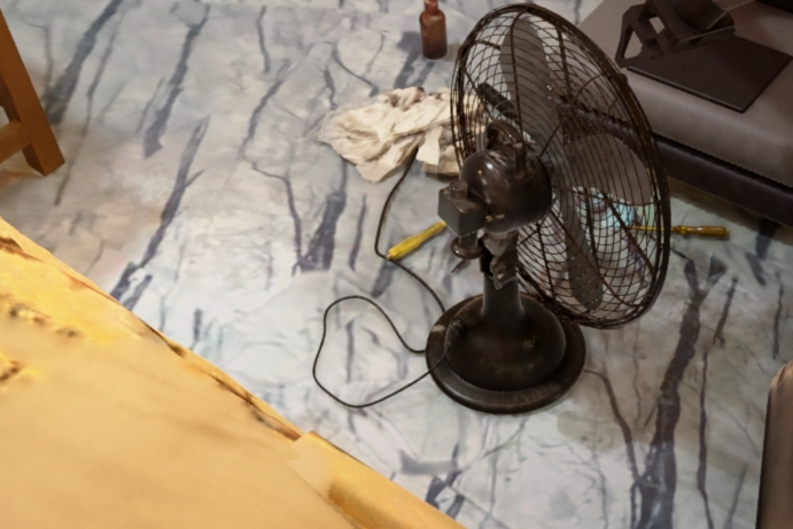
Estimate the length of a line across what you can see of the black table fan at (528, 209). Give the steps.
True span ≈ 30.3 cm
Edge pixels: (438, 202), (670, 222)
Apparent span = sqrt((670 - 438)^2 + (222 - 202)^2) = 233 px
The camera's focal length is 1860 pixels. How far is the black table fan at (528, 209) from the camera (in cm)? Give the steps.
Distance = focal length * true span / apparent span = 1860 * 30.3 / 233 = 241.9 cm
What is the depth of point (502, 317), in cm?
262.7
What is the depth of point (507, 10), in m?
2.475
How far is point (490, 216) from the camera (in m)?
2.447
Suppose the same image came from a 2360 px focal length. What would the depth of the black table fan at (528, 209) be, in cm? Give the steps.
Distance = focal length * true span / apparent span = 2360 * 30.3 / 233 = 306.9 cm
